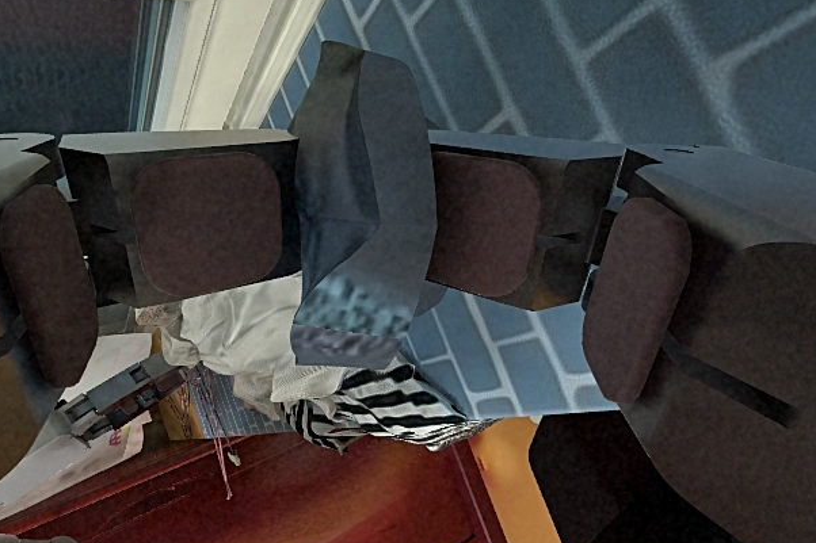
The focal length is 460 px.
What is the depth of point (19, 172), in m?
0.067
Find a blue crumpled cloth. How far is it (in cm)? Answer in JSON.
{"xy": [389, 251], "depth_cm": 8.3}
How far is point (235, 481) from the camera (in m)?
1.169
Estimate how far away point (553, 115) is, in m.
0.217
